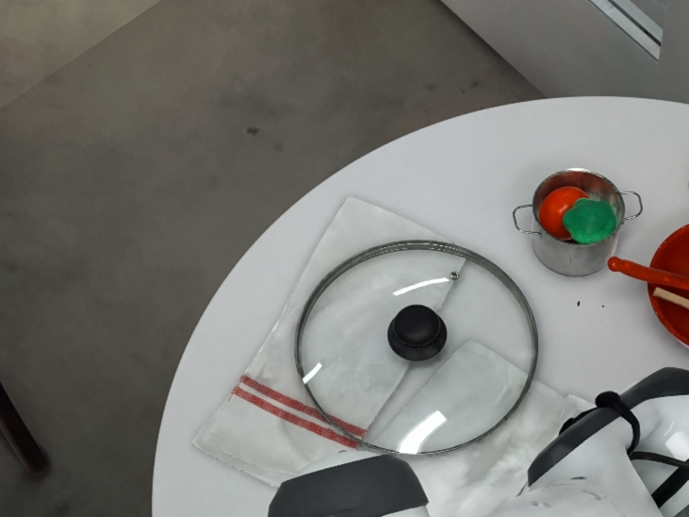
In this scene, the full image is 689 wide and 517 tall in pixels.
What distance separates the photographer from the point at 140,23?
3.050 metres

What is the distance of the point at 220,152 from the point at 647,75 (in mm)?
680

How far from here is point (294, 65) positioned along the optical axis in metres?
2.990

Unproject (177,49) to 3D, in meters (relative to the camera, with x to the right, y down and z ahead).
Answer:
(-0.266, -0.333, 3.019)

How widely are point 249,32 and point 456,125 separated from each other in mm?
1032

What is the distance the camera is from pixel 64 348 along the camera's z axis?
274.6 cm

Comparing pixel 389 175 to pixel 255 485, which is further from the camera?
pixel 389 175

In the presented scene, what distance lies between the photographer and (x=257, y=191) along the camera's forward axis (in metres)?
2.871

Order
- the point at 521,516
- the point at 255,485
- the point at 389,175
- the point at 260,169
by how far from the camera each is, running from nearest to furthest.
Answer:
the point at 521,516, the point at 255,485, the point at 389,175, the point at 260,169

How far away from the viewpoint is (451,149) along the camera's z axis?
6.699ft

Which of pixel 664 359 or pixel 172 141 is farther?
pixel 172 141

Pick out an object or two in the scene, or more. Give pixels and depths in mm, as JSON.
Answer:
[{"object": "small silver pot", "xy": [595, 257], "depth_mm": 1920}, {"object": "glass pot lid", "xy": [401, 361], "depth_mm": 1871}]

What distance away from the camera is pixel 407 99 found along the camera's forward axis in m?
2.945

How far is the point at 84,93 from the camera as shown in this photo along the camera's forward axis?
298.3 centimetres

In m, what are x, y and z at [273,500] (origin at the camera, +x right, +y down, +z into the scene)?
(-0.046, 0.157, 1.223)

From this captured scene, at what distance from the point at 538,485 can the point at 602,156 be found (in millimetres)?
746

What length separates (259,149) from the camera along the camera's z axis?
9.548 ft

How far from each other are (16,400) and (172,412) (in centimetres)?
86.3
